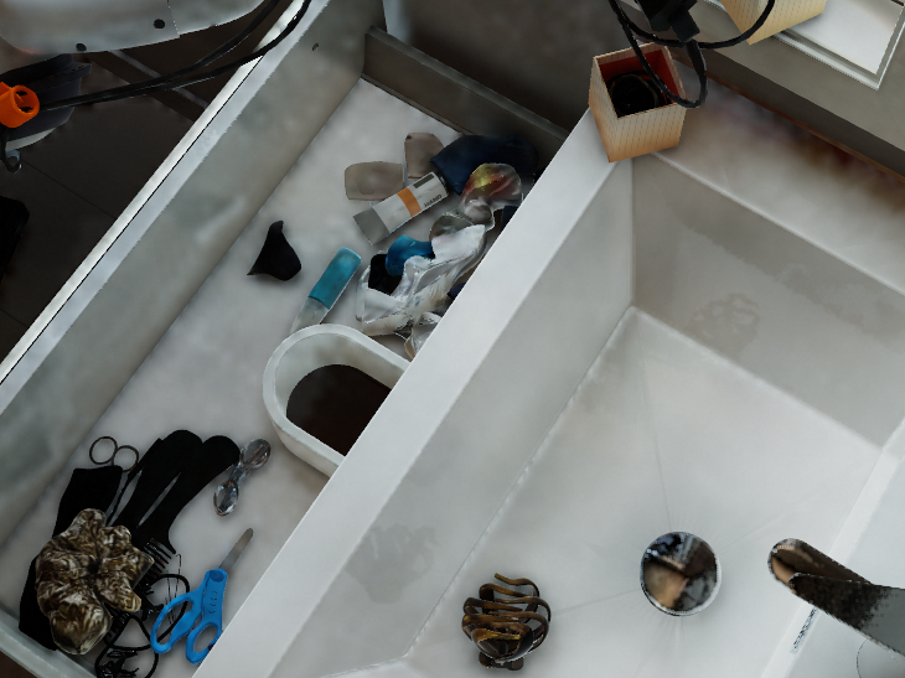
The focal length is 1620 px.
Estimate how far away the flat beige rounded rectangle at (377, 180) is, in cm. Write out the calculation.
Physical size ≈ 6.3 cm
Opposite edges: (344, 180), (403, 180)
Size in the image = 403 - 344 = 59 px
Distance = focal length · physical size / size in the image = 1620 · 6.3 / 59 = 173.0 cm
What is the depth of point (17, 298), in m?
2.31
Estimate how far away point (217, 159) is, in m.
1.54
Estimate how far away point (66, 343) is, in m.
1.45
